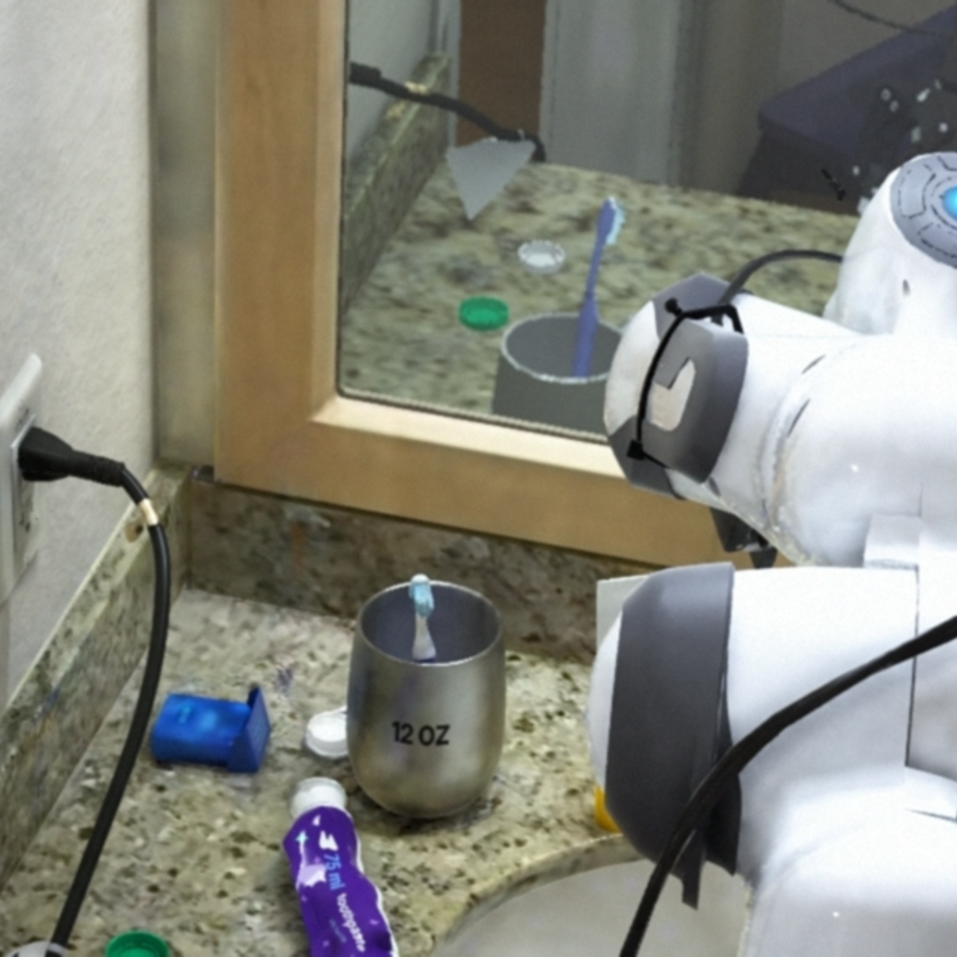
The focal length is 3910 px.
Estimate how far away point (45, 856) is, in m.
2.09
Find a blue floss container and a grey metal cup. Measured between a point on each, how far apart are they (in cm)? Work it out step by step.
Blue floss container: at (244, 734), depth: about 214.1 cm
Grey metal cup: at (407, 740), depth: about 209.0 cm
Gap across the image: about 9.3 cm
Depth gap = 214.1 - 209.0 = 5.1 cm
Distance = sqrt(gap across the image^2 + depth gap^2) = sqrt(9.3^2 + 5.1^2) = 10.6 cm
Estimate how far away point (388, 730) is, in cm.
209.0
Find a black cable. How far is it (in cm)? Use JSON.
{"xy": [153, 675], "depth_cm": 194.9}
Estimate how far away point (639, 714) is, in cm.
132.6
